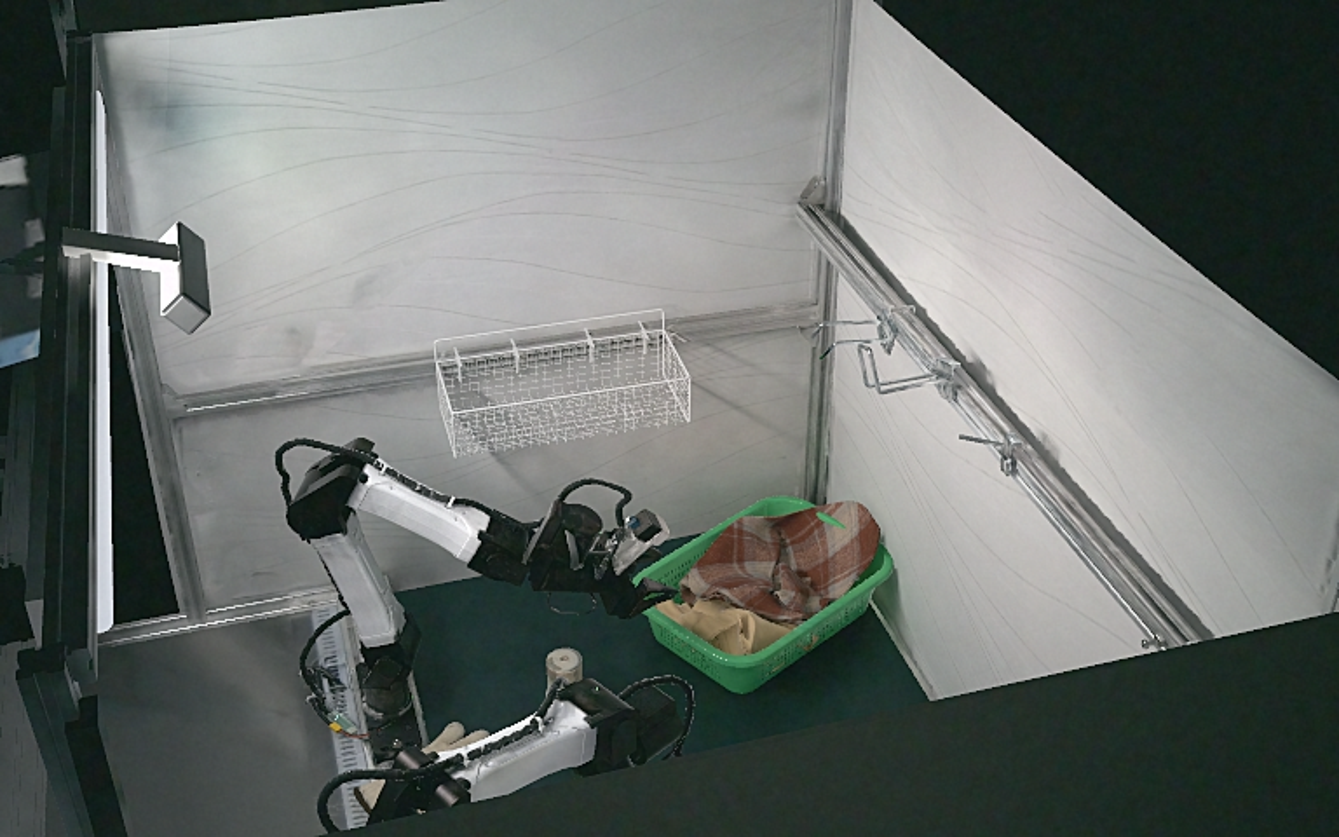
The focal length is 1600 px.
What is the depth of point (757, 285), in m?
2.503
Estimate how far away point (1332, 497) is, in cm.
139.7
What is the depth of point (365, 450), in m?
2.100
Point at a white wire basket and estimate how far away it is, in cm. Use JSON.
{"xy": [440, 377], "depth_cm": 234.5}
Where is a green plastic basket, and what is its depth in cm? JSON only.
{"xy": [853, 607], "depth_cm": 246.1}
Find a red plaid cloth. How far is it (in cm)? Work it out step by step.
Pixel: (781, 565)
Edge pixels: (680, 584), (875, 555)
Size in pixels = sqrt((875 - 680)**2 + (584 - 555)**2) = 197 px
Real size ~ 30.4 cm
Depth = focal length * real size / size in pixels = 1600 * 30.4 / 197 = 246.9 cm
